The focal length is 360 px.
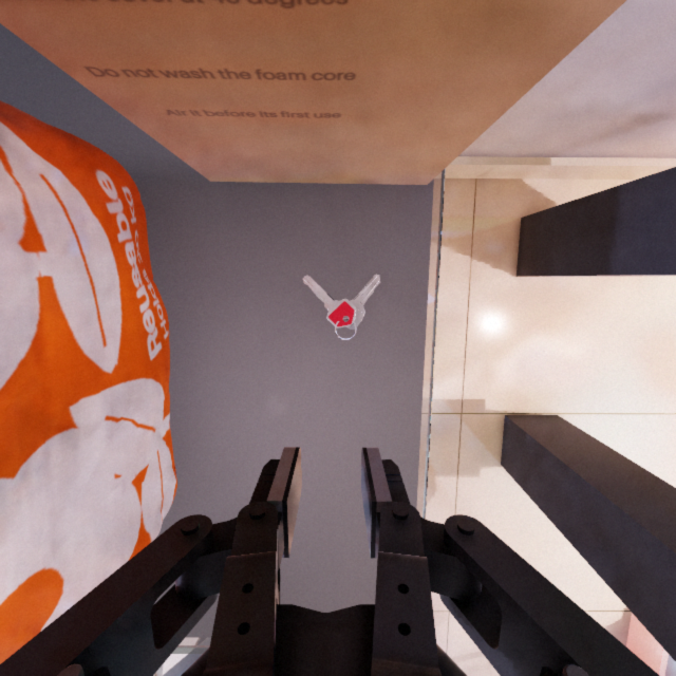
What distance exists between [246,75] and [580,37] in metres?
0.104

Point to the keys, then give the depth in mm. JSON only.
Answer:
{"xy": [353, 315], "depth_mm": 292}

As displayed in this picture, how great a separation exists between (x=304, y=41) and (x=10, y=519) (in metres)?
0.213

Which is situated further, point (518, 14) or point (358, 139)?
point (358, 139)

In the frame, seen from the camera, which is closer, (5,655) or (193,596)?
(193,596)

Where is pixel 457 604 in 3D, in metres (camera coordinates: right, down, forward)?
(0.034, 0.076, 0.103)

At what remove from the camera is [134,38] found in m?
0.105

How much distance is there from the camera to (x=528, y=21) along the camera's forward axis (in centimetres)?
9.8

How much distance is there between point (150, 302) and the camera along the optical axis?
0.824ft

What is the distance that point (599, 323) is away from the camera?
3.016 feet

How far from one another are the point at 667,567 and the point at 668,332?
0.675 metres

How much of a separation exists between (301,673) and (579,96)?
26.88 inches

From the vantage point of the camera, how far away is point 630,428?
966 millimetres

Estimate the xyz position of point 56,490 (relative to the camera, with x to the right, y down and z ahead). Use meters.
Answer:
(-0.137, 0.074, 0.176)

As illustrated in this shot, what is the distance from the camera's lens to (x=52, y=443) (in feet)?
0.565

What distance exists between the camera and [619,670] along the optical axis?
6.9 cm

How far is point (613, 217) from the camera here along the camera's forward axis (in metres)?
0.584
